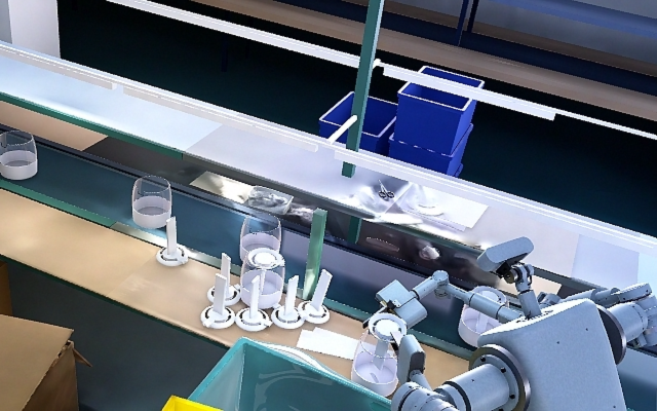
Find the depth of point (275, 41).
2.67 m
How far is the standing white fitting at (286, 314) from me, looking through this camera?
2.53 m
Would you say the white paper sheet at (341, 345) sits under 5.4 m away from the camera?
Yes
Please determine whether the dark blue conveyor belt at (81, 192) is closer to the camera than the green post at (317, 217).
No
